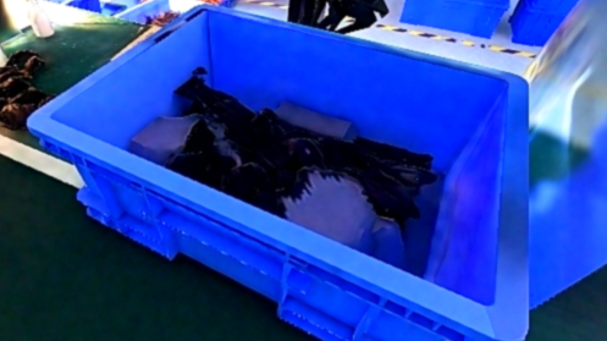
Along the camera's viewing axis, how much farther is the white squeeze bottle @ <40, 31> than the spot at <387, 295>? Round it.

43 centimeters

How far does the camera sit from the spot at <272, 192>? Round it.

40 centimeters

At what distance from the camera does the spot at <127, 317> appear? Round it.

34 centimeters

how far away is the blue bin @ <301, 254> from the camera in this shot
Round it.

25 centimeters

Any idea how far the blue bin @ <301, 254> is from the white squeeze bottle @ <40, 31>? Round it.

77 centimeters

